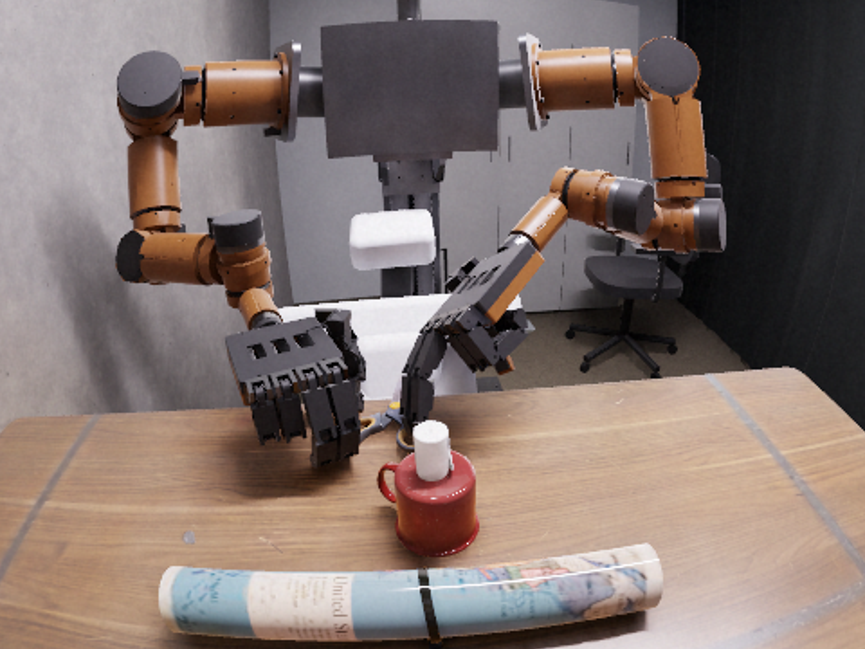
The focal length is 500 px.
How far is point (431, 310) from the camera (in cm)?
101.1
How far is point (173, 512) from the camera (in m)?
0.529
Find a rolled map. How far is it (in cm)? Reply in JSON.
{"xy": [197, 608], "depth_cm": 36.2}
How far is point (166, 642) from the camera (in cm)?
37.7
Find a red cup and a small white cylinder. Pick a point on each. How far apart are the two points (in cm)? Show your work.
Red cup: pixel (422, 523), depth ≈ 46.8 cm
Small white cylinder: pixel (433, 437), depth ≈ 45.4 cm
Gap across the image ≈ 8.8 cm
Depth gap = 46.8 − 45.4 = 1.4 cm
Distance = √(gap across the image² + depth gap²) = √(8.8² + 1.4²) = 8.9 cm
